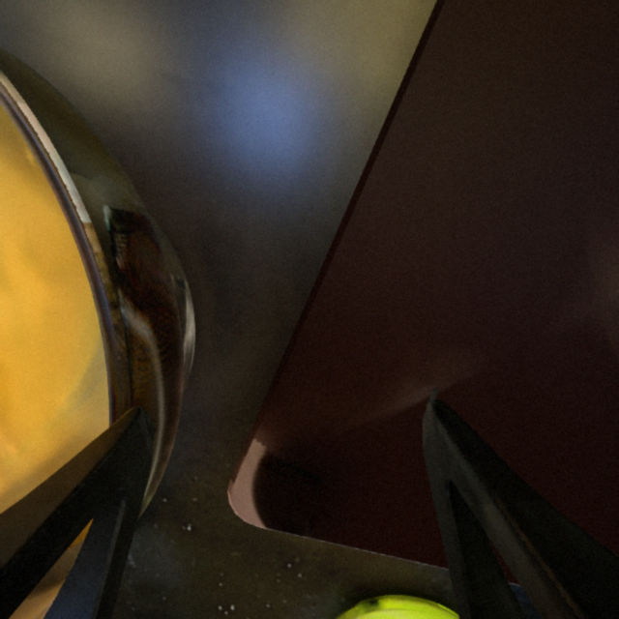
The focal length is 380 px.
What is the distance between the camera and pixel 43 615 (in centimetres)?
14.7

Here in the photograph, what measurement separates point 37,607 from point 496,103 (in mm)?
320

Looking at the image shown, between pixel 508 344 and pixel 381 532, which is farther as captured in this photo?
pixel 381 532

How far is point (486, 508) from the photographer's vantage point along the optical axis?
7.0 centimetres

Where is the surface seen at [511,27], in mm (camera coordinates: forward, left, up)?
(171, -92, 128)

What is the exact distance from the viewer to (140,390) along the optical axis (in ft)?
0.46

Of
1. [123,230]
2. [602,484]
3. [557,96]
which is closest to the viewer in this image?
[123,230]

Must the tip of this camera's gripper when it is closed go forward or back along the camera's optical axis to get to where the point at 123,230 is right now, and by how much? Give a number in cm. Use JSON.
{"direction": "forward", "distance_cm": 3.7}

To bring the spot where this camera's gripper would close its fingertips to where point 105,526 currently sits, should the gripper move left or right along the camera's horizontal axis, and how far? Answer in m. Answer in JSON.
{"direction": "left", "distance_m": 0.042}

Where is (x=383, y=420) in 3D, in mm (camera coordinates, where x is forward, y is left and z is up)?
(206, -40, -61)

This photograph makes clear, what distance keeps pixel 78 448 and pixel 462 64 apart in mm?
265

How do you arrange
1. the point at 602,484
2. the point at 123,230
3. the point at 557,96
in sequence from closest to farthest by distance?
the point at 123,230 < the point at 557,96 < the point at 602,484

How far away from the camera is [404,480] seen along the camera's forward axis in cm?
20.9

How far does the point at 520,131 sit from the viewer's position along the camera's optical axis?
176mm

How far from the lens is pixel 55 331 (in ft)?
0.60

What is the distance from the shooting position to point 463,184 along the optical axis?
183 millimetres

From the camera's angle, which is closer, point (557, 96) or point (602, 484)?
point (557, 96)

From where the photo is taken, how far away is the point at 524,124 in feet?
0.58

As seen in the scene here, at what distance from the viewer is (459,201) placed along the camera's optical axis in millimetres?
184

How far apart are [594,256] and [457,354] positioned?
0.08m

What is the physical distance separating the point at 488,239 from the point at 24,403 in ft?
0.81

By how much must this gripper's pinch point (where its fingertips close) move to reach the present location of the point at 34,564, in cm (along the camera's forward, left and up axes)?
(-4.4, 3.8, -1.1)

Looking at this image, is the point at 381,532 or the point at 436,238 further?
the point at 381,532

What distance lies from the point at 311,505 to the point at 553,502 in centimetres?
13.0

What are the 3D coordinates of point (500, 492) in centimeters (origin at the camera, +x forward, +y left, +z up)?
(6.8, -3.5, -3.3)

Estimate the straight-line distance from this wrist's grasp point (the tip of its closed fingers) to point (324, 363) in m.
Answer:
0.10

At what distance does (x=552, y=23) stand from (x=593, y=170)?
6.8 centimetres
